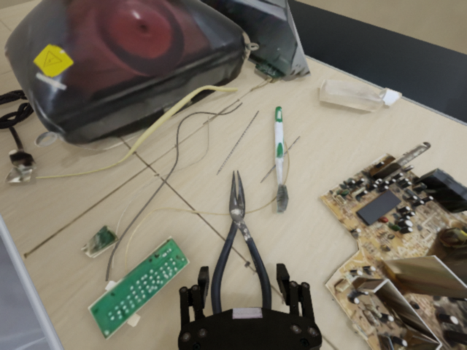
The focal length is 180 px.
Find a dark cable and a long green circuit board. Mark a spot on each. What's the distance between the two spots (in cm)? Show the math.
Dark cable: at (18, 160), depth ≈ 25.1 cm
Long green circuit board: at (163, 264), depth ≈ 19.3 cm
Offset in the image plane ≈ 25.4 cm
Depth offset = 25.1 − 19.3 = 5.8 cm
Distance = √(offset in the image plane² + depth offset²) = √(25.4² + 5.8²) = 26.1 cm
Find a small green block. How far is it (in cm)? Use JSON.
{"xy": [99, 241], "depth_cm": 20.7}
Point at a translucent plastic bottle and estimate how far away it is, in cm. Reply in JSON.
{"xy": [368, 98], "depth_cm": 31.4}
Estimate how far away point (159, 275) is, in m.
0.189
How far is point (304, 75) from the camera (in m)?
0.358
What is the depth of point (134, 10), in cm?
23.2
